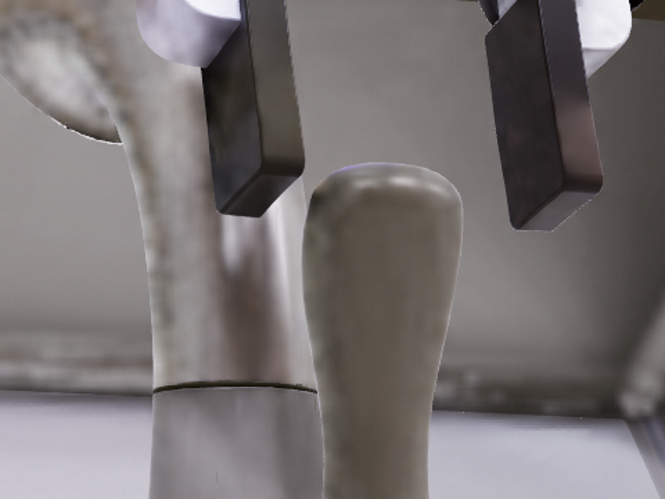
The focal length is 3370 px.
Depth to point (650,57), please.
Approximately 42.9 inches.

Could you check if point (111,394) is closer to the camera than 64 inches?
yes

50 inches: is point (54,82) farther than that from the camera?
no

